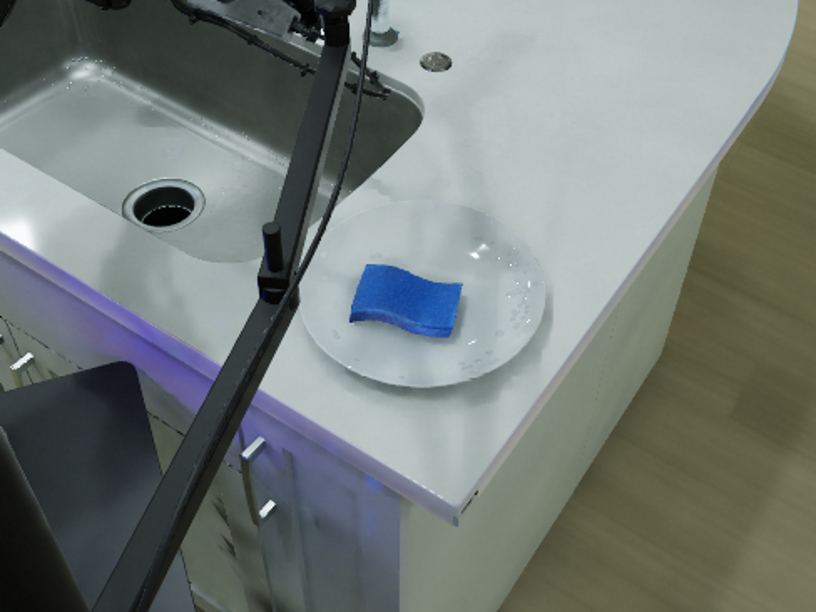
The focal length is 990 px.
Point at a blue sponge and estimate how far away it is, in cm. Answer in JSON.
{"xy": [418, 306], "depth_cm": 106.0}
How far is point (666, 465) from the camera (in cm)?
205.8
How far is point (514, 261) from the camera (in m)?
1.14
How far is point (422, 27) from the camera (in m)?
1.49
